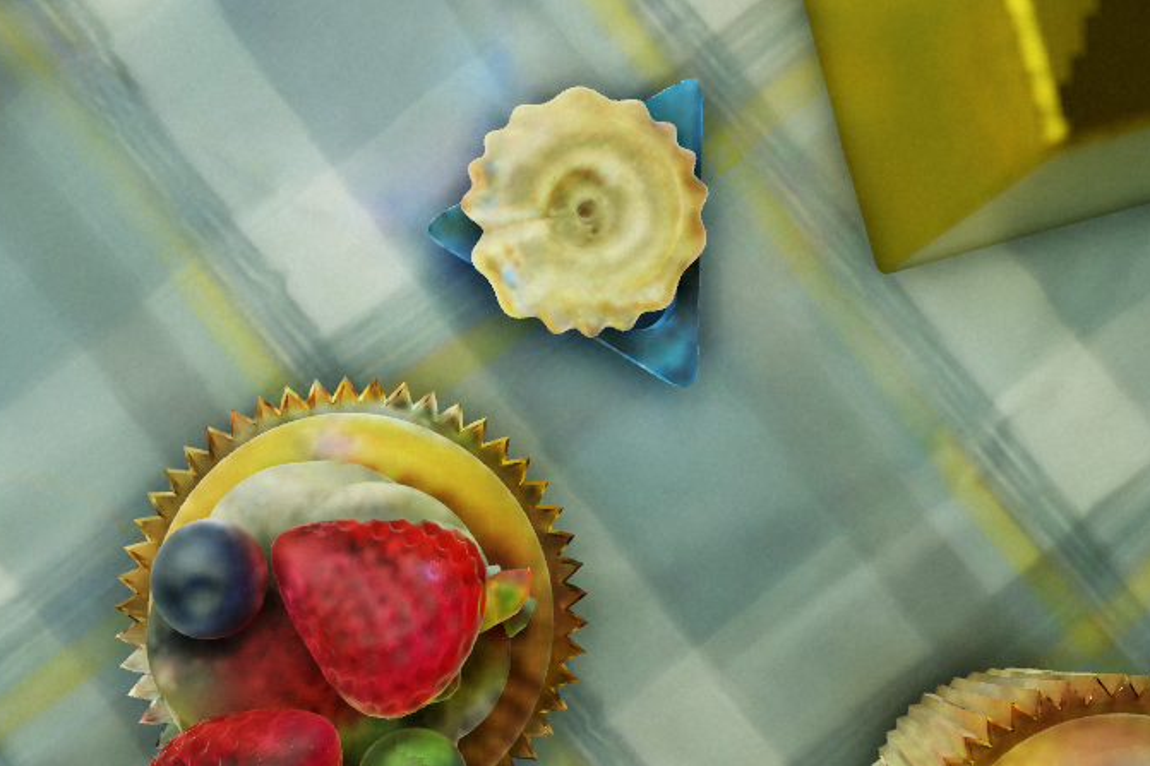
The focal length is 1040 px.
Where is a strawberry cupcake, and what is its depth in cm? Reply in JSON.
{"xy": [405, 600], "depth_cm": 12.0}
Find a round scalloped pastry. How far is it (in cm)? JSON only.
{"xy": [583, 156], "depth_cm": 17.0}
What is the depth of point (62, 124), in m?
0.185
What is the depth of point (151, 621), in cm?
13.3
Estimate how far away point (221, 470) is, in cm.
14.8
